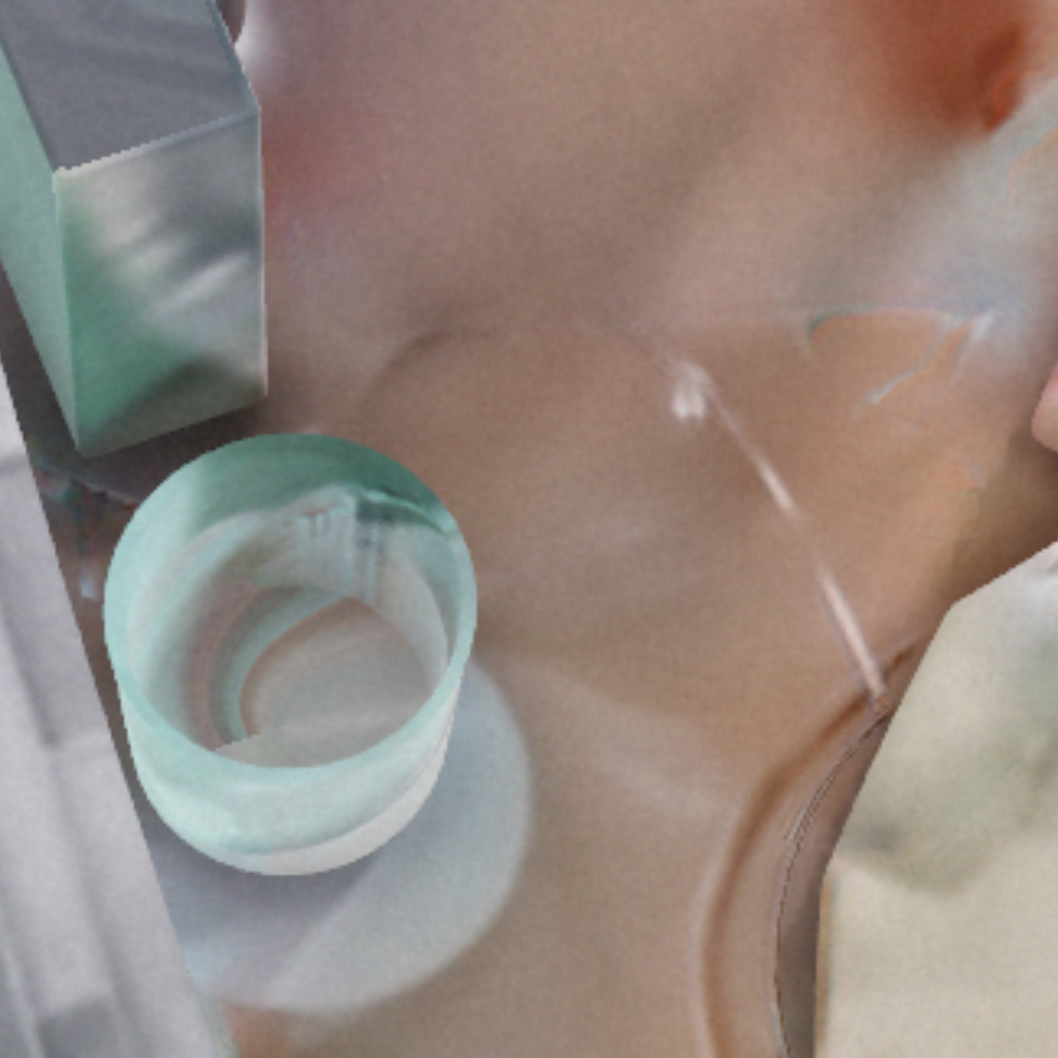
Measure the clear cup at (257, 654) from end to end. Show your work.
Real size ≈ 4.9 cm
Opposite edges: (111, 654), (469, 654)
Apparent size = 469 - 111 = 358 px
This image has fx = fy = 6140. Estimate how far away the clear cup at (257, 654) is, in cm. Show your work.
Depth = focal length * real size / apparent size = 6140 * 4.9 / 358 = 84.0 cm
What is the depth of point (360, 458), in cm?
84.7
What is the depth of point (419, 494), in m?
0.845
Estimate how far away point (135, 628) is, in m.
0.863
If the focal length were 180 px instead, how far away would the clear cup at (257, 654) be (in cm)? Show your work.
Depth = focal length * real size / apparent size = 180 * 4.9 / 358 = 2.5 cm
